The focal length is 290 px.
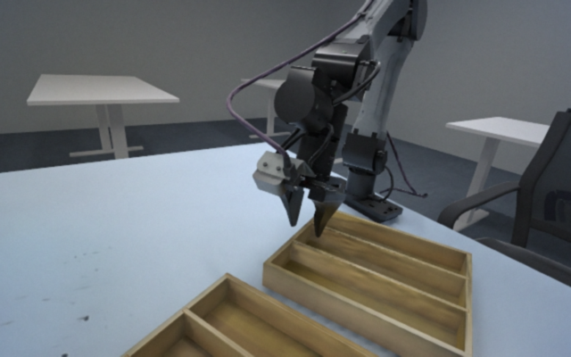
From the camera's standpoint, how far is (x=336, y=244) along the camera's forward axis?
0.49m

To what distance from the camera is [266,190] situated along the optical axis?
0.37m

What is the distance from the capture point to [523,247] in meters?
1.13

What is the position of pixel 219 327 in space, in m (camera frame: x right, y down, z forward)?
(-0.077, 0.175, 0.341)

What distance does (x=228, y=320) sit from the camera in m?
0.35

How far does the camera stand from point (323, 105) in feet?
1.18

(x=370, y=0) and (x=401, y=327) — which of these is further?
(x=370, y=0)

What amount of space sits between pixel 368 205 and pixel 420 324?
286mm

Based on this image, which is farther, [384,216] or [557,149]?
[557,149]

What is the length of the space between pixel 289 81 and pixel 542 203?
1.19 meters

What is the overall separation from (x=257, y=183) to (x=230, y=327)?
0.17m

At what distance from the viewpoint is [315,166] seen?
1.358ft

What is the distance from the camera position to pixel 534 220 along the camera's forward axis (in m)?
1.10

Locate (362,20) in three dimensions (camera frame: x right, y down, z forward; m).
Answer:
(0.117, -0.241, 0.444)

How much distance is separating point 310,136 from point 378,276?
21.2 centimetres

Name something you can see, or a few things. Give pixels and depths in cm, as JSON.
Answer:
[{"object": "wooden utensil box", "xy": [393, 300], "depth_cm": 39.3}]

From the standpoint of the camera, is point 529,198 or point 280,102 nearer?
point 280,102

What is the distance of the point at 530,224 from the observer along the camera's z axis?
110.9 cm
